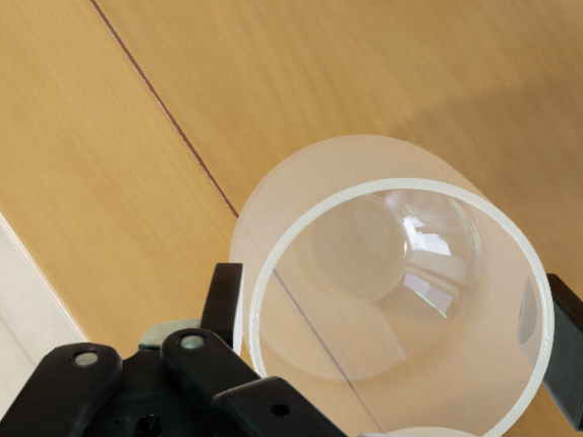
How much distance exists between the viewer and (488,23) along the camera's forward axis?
0.25m

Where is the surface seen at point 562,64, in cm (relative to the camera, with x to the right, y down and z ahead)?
(11.0, -6.3, 25.0)

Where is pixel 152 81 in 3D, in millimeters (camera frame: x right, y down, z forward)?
(-57, -56, 248)

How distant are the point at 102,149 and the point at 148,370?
0.509ft

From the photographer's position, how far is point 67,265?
25.4 centimetres

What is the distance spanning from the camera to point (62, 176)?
25.0 centimetres

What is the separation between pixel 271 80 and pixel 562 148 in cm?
12.3

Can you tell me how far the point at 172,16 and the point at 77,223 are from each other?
0.09 m

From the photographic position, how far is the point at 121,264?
0.833 ft

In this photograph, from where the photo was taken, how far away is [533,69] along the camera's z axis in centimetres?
25.0

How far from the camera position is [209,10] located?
246 mm

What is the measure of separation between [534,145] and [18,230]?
216 mm

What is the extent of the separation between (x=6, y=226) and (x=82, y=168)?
0.04 meters

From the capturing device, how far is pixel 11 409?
3.72 inches

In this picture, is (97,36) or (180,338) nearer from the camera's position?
(180,338)

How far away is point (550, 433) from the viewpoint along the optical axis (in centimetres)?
26.3

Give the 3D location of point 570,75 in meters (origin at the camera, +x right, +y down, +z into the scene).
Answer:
(0.114, -0.058, 0.250)

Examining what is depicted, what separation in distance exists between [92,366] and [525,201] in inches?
7.93

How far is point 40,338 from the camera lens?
1.14 m

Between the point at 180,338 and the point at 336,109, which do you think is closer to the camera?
the point at 180,338

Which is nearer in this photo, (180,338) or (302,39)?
(180,338)
